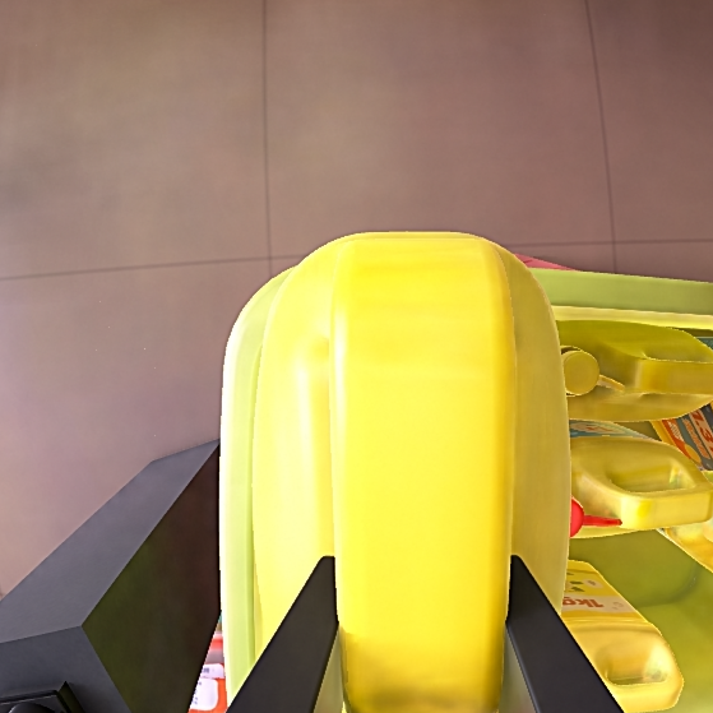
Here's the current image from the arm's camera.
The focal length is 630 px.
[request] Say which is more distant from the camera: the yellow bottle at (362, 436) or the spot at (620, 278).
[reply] The spot at (620, 278) lies farther out.
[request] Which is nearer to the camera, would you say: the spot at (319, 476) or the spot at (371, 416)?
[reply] The spot at (371, 416) is closer to the camera.
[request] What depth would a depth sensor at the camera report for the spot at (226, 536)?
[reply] Around 32.8 centimetres.
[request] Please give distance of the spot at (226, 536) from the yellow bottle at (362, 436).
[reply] Around 27.5 centimetres, point to point.
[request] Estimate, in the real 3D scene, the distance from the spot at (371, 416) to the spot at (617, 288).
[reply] Somewhere around 28.8 centimetres.
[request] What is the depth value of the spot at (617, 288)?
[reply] The depth is 32.4 centimetres.
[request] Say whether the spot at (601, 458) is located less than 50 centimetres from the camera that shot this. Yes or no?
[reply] Yes.
